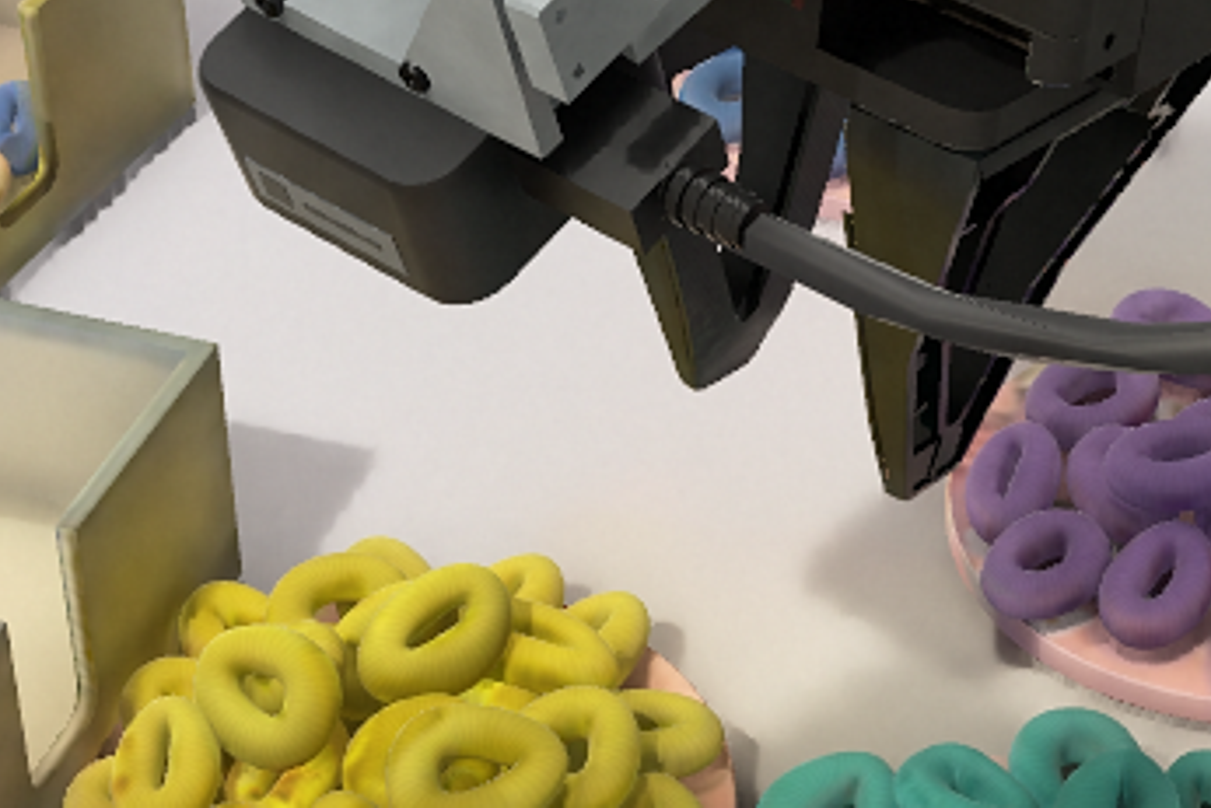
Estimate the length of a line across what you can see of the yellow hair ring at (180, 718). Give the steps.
Real size: about 1.5 cm
Opposite edges: (116, 752), (220, 752)
Size in the image = 220 - 116 = 104 px
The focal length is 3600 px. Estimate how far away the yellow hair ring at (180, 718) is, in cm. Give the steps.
Depth = focal length * real size / size in the image = 3600 * 1.5 / 104 = 51.9 cm
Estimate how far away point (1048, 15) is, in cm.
43.3
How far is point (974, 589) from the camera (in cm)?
59.9
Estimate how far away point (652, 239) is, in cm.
41.4
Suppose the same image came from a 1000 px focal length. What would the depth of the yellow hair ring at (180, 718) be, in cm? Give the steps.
Depth = focal length * real size / size in the image = 1000 * 1.5 / 104 = 14.4 cm
